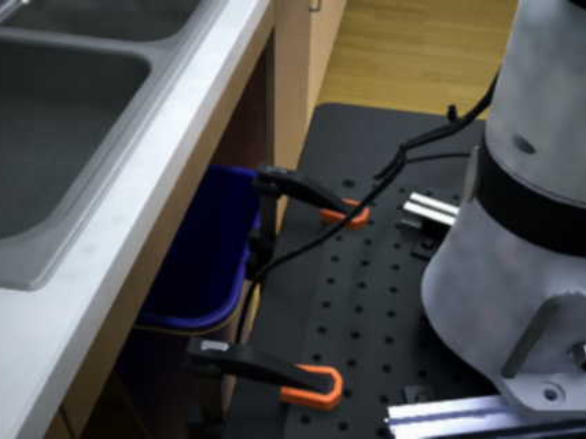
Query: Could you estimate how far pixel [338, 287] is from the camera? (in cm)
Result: 51.9
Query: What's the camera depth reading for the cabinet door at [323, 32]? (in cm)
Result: 209.7
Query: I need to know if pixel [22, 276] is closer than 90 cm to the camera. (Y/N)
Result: Y.
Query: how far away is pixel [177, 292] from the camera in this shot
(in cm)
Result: 141.7
